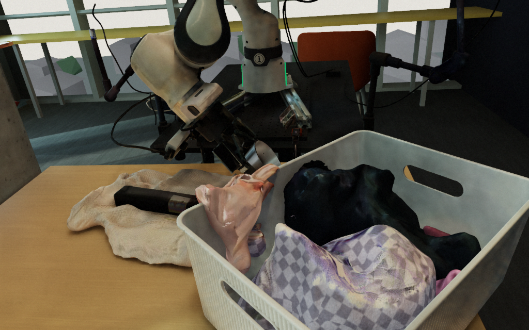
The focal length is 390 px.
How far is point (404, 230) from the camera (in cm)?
51.3
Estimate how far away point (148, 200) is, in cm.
74.7
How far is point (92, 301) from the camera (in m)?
0.582
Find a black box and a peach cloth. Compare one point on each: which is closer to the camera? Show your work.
Black box: pixel (166, 203), depth ≈ 73.8 cm
Peach cloth: pixel (245, 195), depth ≈ 51.1 cm
Comparison: 51.1 < 73.8
Closer to the camera: peach cloth
